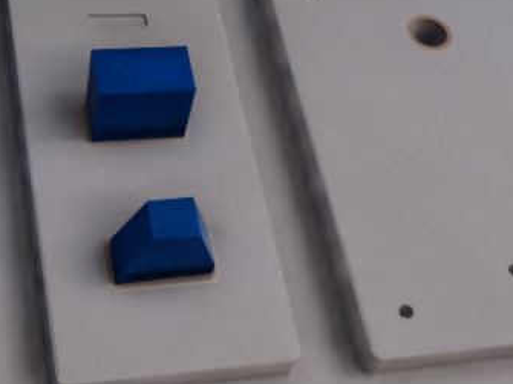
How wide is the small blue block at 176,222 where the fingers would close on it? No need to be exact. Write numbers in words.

two centimetres

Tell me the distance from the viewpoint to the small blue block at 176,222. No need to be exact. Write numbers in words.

twenty-two centimetres

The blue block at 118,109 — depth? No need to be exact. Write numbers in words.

twenty-three centimetres

